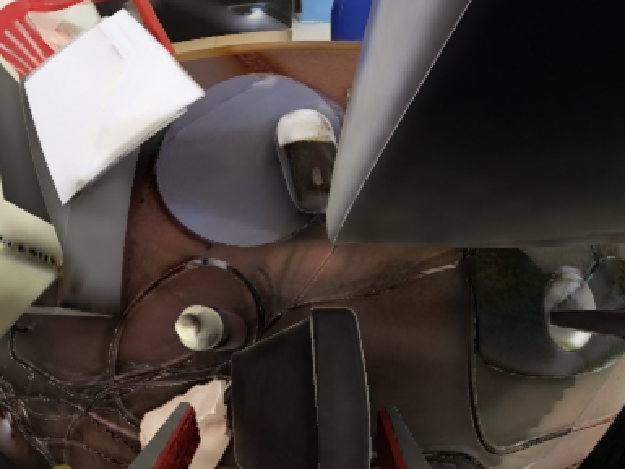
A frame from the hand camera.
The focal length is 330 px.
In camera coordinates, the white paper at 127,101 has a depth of 24.2cm.
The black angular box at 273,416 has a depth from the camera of 10.8cm.
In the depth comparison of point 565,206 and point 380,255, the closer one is point 565,206.
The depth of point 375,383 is 27.9cm.
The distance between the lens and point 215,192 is 33.5cm.
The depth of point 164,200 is 33.4cm.
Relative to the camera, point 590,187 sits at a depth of 6.7cm.
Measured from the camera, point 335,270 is 31.3cm away.
